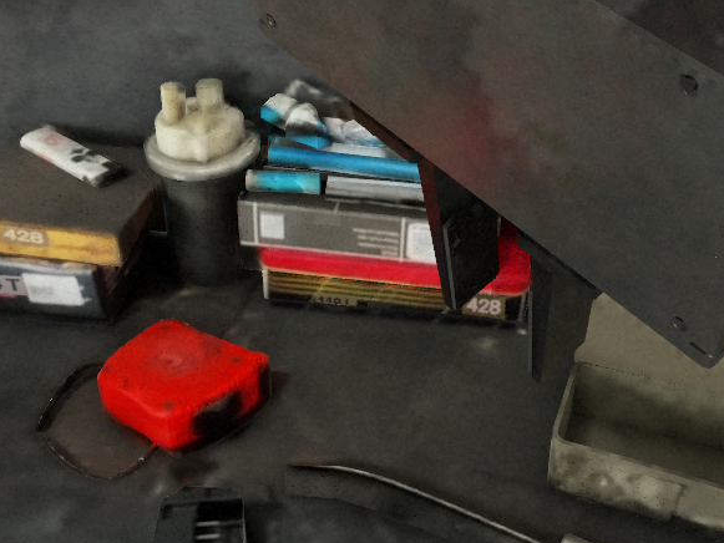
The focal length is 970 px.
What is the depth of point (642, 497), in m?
0.488
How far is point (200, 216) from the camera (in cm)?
58.4
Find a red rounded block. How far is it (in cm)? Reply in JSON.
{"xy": [198, 386], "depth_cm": 50.4}
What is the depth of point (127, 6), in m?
0.567
